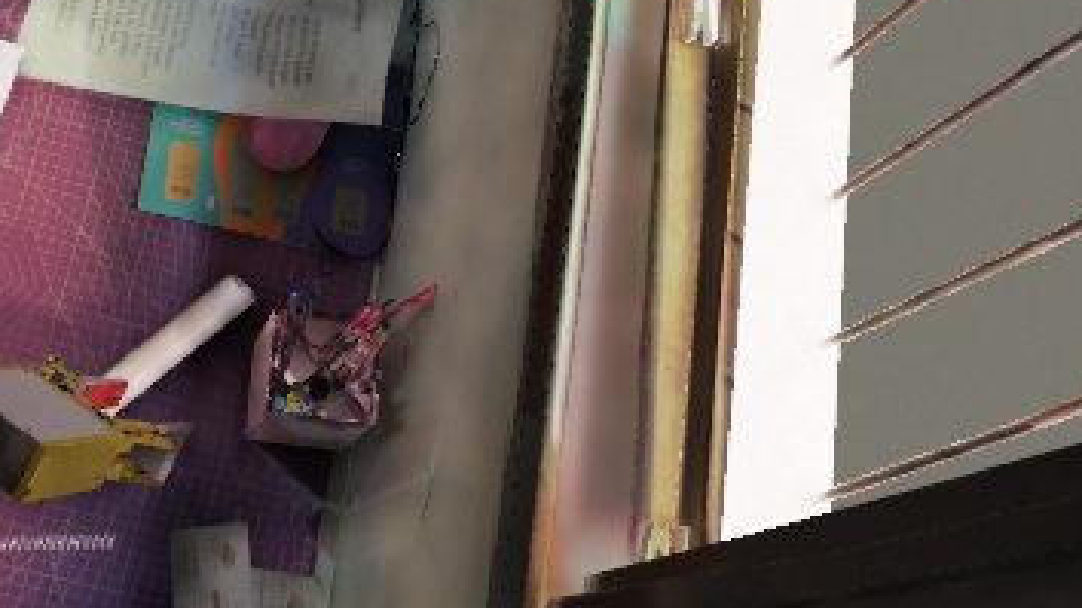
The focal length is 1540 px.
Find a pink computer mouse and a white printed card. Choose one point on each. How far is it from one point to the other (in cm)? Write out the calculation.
Pink computer mouse: at (285, 139), depth ≈ 125.3 cm
White printed card: at (224, 569), depth ≈ 116.4 cm
Gap across the image ≈ 33.5 cm
Depth gap = 125.3 − 116.4 = 8.9 cm
Straight-line distance = √(gap across the image² + depth gap²) = √(33.5² + 8.9²) = 34.7 cm
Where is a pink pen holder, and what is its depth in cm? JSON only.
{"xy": [362, 413], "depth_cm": 113.2}
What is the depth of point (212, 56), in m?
1.268
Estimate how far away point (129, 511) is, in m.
1.164
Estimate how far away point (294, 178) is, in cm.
127.5
